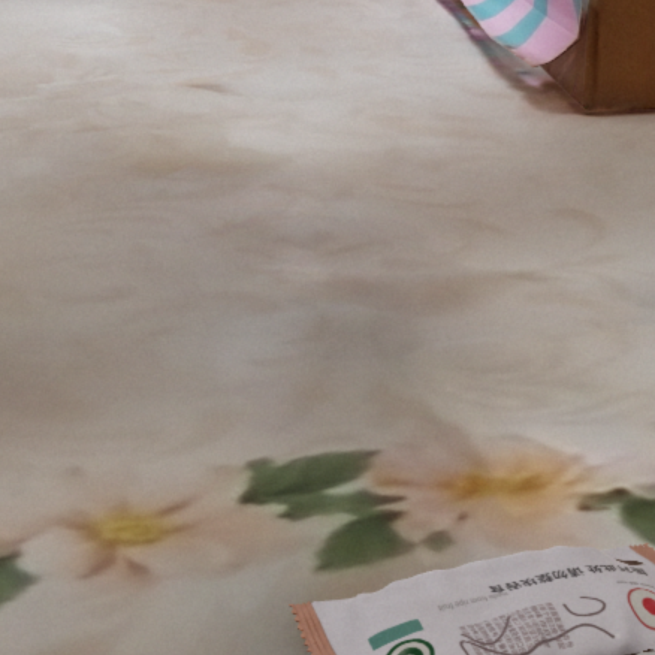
Depth of the small white packet seen at (551, 597) from the viewer?
A: 17.5 in
B: 8.0 in
=> B
Need depth of point (504, 26) from the camera.
A: 5.5 in
B: 35.5 in
C: 19.1 in
D: 10.3 in
=> C
I want to know how far point (343, 606) is from the camera.
A: 32.5 in
B: 8.2 in
C: 20.6 in
D: 13.0 in
=> B
What's the depth of point (431, 613) in this frame?
A: 4.2 in
B: 7.9 in
=> B
